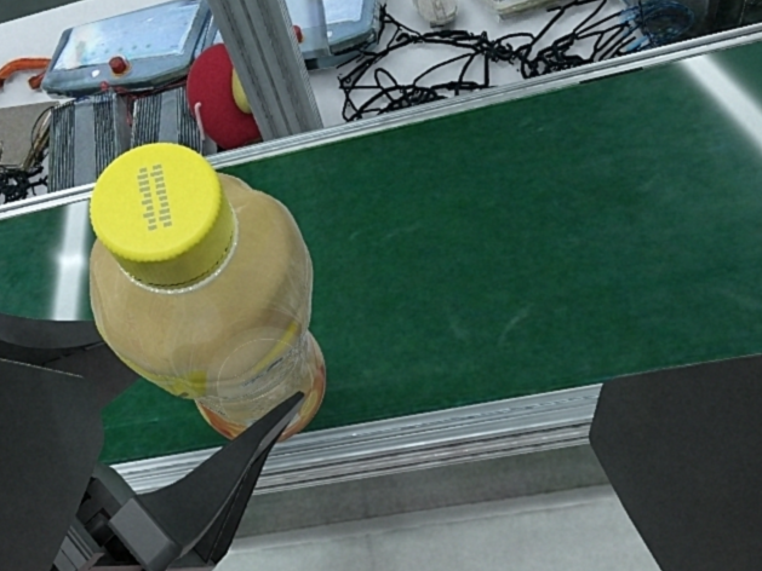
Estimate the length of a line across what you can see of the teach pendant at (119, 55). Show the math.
Real size ≈ 28.9 cm
Endpoints: (43, 76), (207, 32)
Size in pixels = √((207 − 43)² + (76 − 32)²) = 170 px
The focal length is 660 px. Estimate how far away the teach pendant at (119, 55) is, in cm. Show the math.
Distance = focal length × real size / size in pixels = 660 × 28.9 / 170 = 112.2 cm
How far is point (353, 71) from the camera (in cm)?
106.7
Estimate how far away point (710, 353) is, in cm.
36.6
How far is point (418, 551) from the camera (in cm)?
53.3
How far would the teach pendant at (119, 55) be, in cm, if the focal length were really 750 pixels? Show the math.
Distance = focal length × real size / size in pixels = 750 × 28.9 / 170 = 127.5 cm
